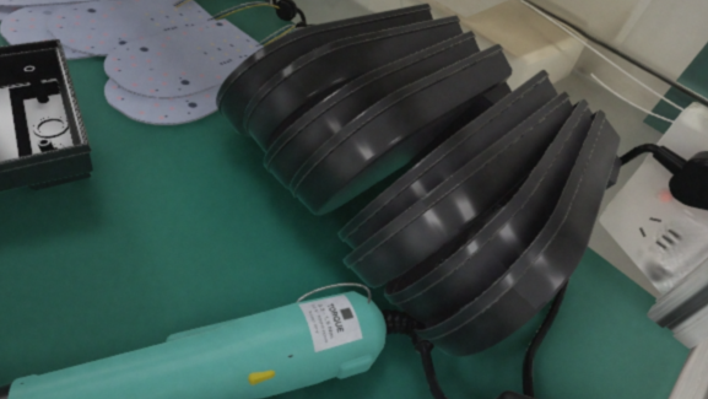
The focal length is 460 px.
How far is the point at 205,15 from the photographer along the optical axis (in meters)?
0.50

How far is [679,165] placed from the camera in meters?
0.30

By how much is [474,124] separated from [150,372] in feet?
0.68

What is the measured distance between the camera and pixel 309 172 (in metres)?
0.28

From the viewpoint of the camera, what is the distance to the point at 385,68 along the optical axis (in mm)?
294

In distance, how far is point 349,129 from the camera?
26.3cm

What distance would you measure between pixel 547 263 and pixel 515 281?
18 mm

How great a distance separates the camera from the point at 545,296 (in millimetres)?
214

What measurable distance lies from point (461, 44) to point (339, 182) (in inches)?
6.37

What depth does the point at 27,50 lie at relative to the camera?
31.8cm

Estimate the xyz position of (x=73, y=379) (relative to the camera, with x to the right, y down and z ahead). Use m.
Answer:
(-0.120, 0.077, 0.196)

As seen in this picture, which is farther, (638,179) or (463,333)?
(638,179)

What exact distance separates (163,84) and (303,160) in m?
0.19

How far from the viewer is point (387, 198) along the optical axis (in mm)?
250

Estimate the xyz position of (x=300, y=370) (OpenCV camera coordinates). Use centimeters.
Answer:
(-2.6, 8.3, 22.4)

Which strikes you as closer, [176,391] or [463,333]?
[176,391]
